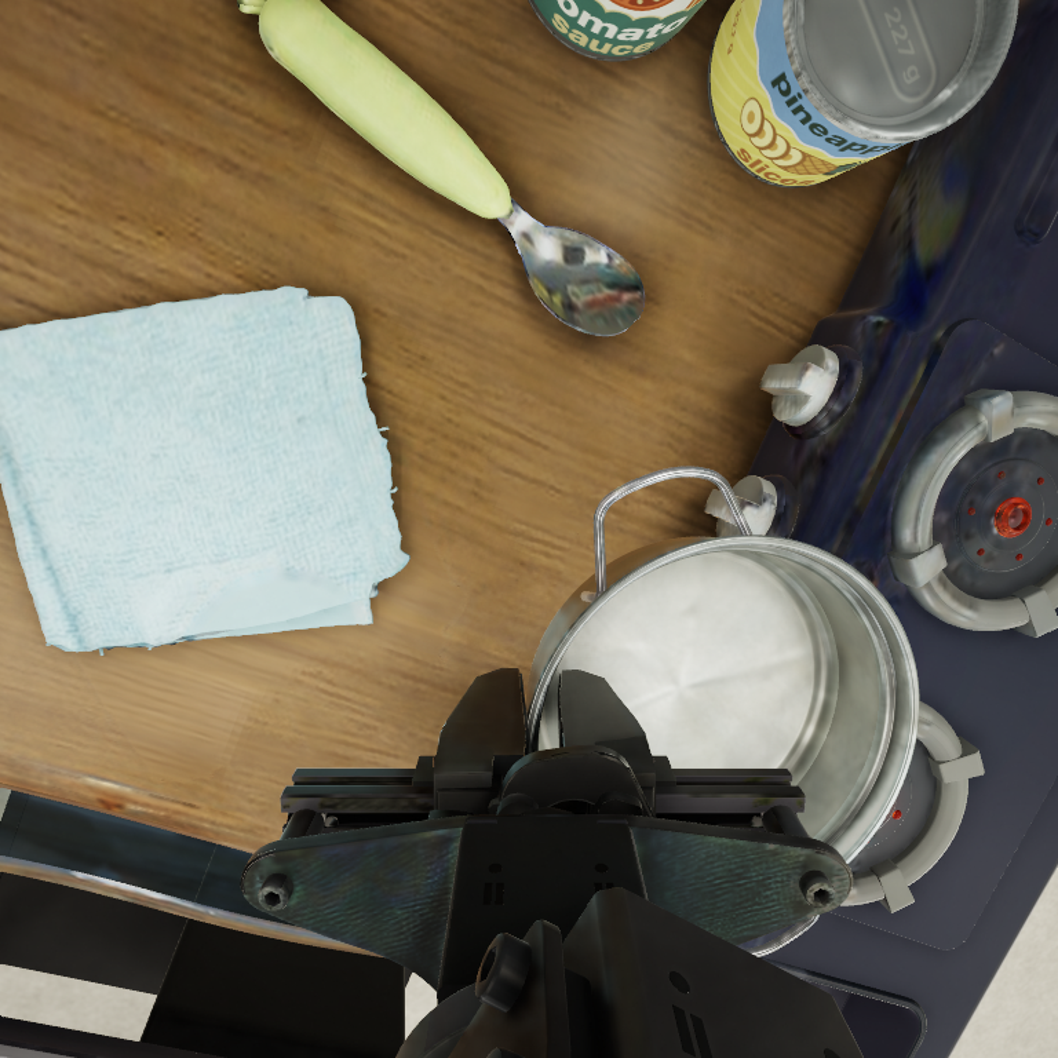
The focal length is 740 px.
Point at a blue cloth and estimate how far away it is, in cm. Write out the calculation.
Location: (244, 498)
Opposite edges: (4, 498), (386, 447)
Span in the image = √((386 - 4)² + (498 - 447)²) = 385 px
True span ≈ 12.1 cm
Depth = focal length × true span / span in the image = 740 × 12.1 / 385 = 23.3 cm
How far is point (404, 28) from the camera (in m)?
0.229
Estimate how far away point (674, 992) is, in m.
0.063
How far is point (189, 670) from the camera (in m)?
0.259
